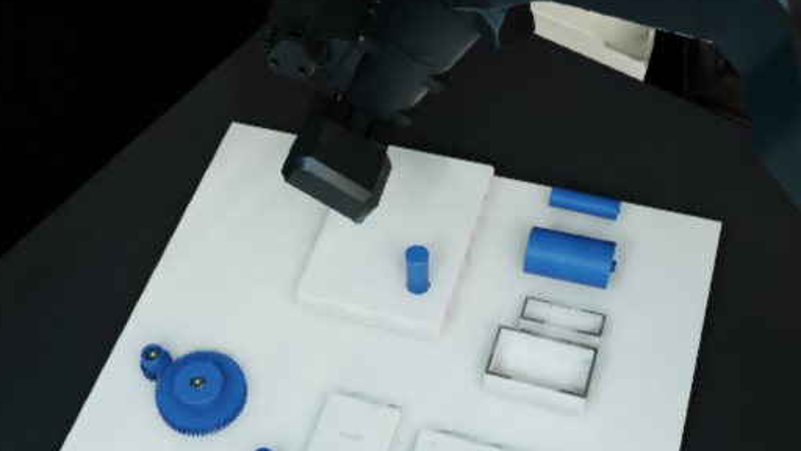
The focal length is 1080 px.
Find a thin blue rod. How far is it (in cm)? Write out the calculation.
Location: (574, 201)
Edges: (549, 195), (619, 211)
Size in the image = √((619 - 549)² + (211 - 195)²) = 72 px
Physical size ≈ 5.0 cm
Depth = focal length · physical size / size in the image = 1080 · 5.0 / 72 = 75.0 cm
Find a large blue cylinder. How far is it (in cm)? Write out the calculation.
Location: (584, 251)
Edges: (525, 249), (614, 266)
Size in the image = √((614 - 525)² + (266 - 249)²) = 91 px
Physical size ≈ 6.0 cm
Depth = focal length · physical size / size in the image = 1080 · 6.0 / 91 = 71.2 cm
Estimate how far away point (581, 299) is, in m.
0.753
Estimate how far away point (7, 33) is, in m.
1.282
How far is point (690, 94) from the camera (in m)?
1.518
